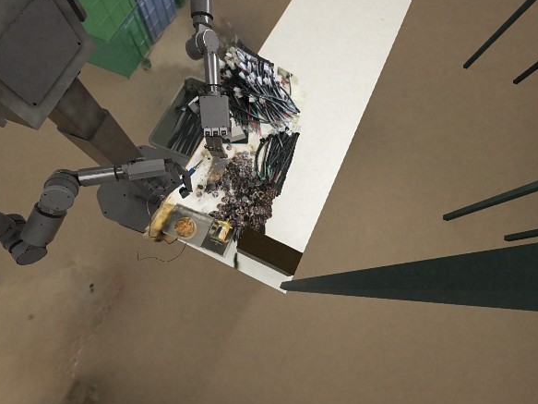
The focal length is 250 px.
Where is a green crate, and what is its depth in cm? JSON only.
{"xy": [123, 44], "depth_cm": 201.6}
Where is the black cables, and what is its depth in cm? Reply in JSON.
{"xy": [275, 153], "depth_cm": 107.7}
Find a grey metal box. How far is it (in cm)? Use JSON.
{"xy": [213, 238], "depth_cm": 87.5}
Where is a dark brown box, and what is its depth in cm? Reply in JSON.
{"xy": [264, 250], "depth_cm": 86.3}
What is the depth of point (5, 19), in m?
0.531
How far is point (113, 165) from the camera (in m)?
0.708
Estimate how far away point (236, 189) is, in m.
1.045
